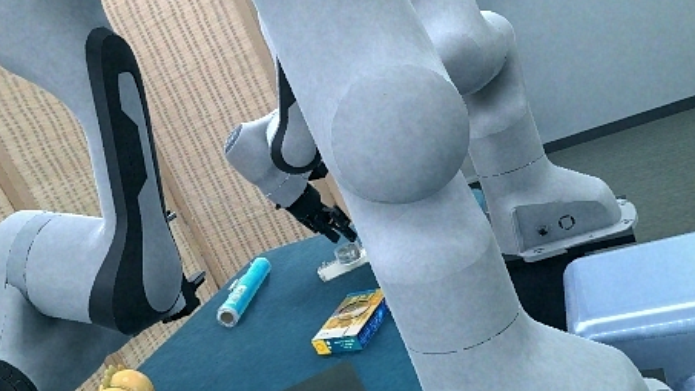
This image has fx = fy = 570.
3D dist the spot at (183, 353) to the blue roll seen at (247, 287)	21.3 centimeters
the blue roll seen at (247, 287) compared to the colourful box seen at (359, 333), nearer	the colourful box
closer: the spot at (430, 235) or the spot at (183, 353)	the spot at (430, 235)
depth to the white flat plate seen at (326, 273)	126.6 centimeters
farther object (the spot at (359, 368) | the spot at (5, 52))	the spot at (359, 368)
